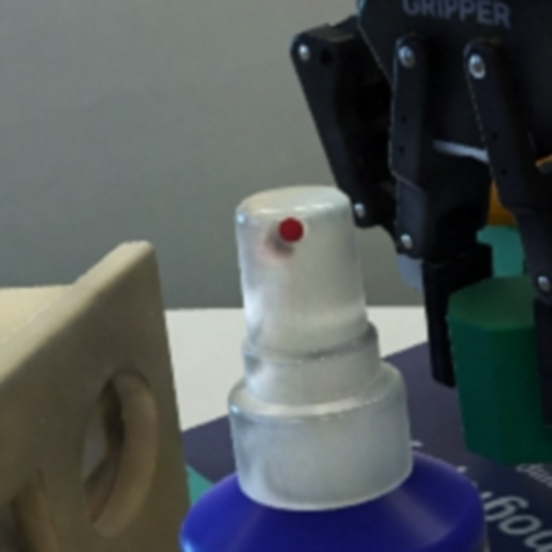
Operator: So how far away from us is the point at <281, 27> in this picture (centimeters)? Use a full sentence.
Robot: The point at <281, 27> is at a depth of 228.7 cm.
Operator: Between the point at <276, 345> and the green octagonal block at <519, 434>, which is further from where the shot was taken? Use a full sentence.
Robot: Depth comparison of the green octagonal block at <519, 434> and the point at <276, 345>: the farther is the green octagonal block at <519, 434>.
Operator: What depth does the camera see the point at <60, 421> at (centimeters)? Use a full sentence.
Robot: Measured from the camera, the point at <60, 421> is 34.0 cm away.
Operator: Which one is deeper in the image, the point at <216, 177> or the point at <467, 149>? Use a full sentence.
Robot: As for the point at <467, 149> and the point at <216, 177>, the farther away is the point at <216, 177>.
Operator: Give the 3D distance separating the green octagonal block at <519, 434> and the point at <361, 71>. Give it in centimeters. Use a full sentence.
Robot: The green octagonal block at <519, 434> and the point at <361, 71> sit about 10.9 cm from each other.
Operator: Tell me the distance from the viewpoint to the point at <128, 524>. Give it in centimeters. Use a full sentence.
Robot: The depth at the point at <128, 524> is 37.9 cm.
